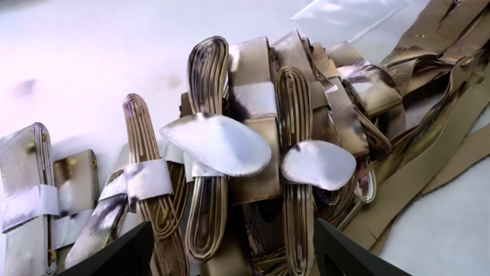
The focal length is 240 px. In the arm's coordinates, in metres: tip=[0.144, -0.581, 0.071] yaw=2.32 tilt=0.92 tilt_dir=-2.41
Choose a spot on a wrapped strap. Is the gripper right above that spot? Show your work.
Wrapped strap: at (218, 161)
Where the gripper would land: (234, 252)
Offset right in the picture ≈ -0.012 m
Offset up in the picture ≈ 0.058 m
Picture right, in the arm's axes = (cos(yaw), sin(yaw)) = (cos(2.32), sin(2.32)) = (-0.681, 0.732)
Picture up, in the arm's axes = (-sin(yaw), cos(yaw)) = (-0.732, -0.681)
Move = offset right × picture right + offset up × picture up = -0.012 × (-0.681, 0.732) + 0.058 × (-0.732, -0.681) = (-0.034, -0.048) m
New position = tip + move = (0.144, -0.581) + (-0.034, -0.048) = (0.110, -0.629) m
Distance to move = √((-0.034)² + (-0.048)²) = 0.059 m
Lined up (within 0.02 m)? 0.059 ≥ 0.02, so no
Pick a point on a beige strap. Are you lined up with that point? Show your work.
Beige strap: at (455, 129)
Where the gripper would land: (234, 252)
Offset right in the picture ≈ 0.346 m
Offset up in the picture ≈ 0.175 m
Picture right, in the arm's axes = (cos(yaw), sin(yaw)) = (cos(2.32), sin(2.32)) = (-0.681, 0.732)
Picture up, in the arm's axes = (-sin(yaw), cos(yaw)) = (-0.732, -0.681)
Move = offset right × picture right + offset up × picture up = 0.346 × (-0.681, 0.732) + 0.175 × (-0.732, -0.681) = (-0.364, 0.134) m
New position = tip + move = (0.144, -0.581) + (-0.364, 0.134) = (-0.220, -0.447) m
Distance to move = √((-0.364)² + 0.134²) = 0.388 m
Lined up (within 0.02 m)? 0.388 ≥ 0.02, so no
